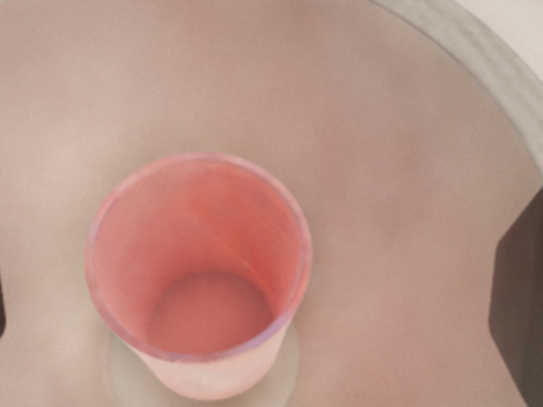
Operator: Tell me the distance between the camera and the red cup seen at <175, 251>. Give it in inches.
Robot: Somewhere near 7.3 inches.
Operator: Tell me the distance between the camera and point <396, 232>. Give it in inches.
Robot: Somewhere near 7.5 inches.
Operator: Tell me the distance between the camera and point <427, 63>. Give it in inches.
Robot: Somewhere near 6.7 inches.
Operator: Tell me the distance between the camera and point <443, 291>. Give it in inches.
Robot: Somewhere near 7.0 inches.
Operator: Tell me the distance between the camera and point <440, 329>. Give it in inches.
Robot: Somewhere near 7.0 inches.
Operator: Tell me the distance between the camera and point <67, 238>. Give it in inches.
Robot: Somewhere near 7.8 inches.
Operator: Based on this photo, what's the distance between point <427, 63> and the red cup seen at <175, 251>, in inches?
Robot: About 2.8 inches apart.
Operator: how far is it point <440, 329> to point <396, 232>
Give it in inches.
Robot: It comes to 1.0 inches.
